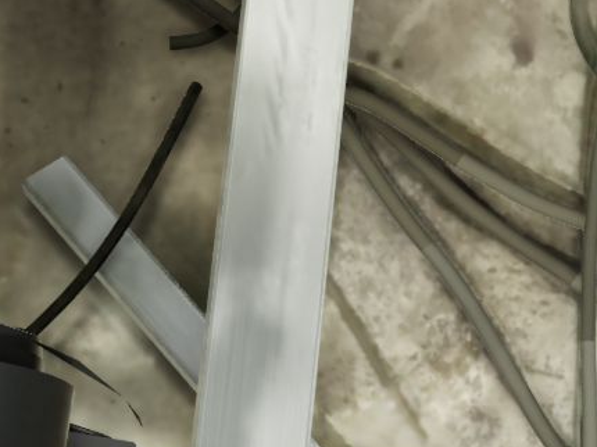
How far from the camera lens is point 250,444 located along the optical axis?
1.004 m

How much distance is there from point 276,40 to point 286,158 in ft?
0.185

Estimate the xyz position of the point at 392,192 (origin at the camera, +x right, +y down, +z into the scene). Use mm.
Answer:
(45, -15, 1129)

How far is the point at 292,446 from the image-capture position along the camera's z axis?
1.006 metres

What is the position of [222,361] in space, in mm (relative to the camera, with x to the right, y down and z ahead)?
(-33, 60, 1014)

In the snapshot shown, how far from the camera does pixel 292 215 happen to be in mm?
1037

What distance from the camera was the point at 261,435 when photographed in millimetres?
1006

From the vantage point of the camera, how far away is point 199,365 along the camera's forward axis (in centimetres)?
108.3

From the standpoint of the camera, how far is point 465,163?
1.118 metres

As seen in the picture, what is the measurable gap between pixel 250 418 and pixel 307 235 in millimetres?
87

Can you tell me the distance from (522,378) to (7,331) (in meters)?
0.455

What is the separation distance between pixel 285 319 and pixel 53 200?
0.144 metres

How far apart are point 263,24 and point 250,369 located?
161 millimetres

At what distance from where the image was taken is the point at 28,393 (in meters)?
0.691

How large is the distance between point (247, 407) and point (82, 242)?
0.136m

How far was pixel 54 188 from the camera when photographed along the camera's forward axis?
3.611 ft

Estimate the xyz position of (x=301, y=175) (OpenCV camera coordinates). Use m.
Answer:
(0.002, -0.021, 1.043)

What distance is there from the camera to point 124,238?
3.596ft
